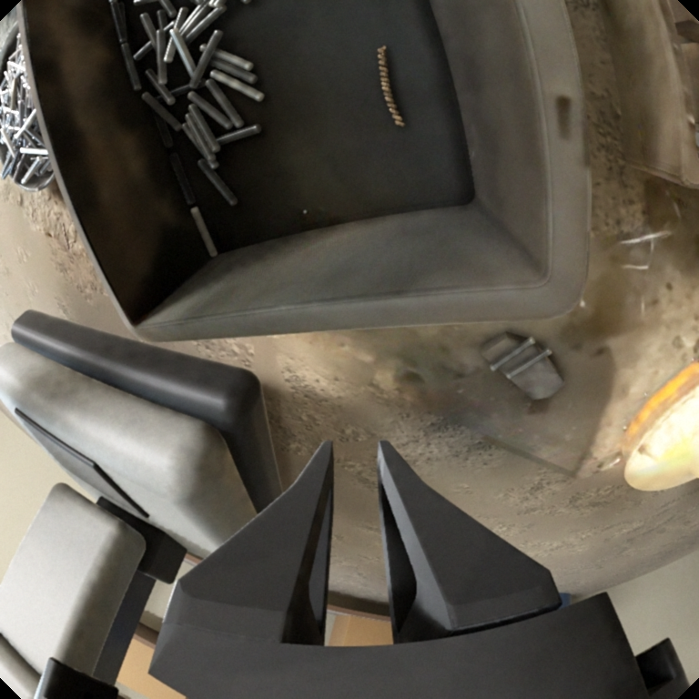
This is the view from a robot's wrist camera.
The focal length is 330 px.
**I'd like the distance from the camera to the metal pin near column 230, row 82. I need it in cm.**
Maybe 18.8 centimeters.

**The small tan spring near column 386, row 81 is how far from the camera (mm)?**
Roughly 176 millimeters from the viewpoint.

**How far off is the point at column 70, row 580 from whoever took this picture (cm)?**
It's about 23.7 centimeters away.

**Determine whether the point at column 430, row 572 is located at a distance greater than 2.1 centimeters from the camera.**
Yep.

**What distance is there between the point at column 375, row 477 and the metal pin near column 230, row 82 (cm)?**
Somewhere around 56.7 centimeters.

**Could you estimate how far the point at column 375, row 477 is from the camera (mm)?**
534 millimeters or so.

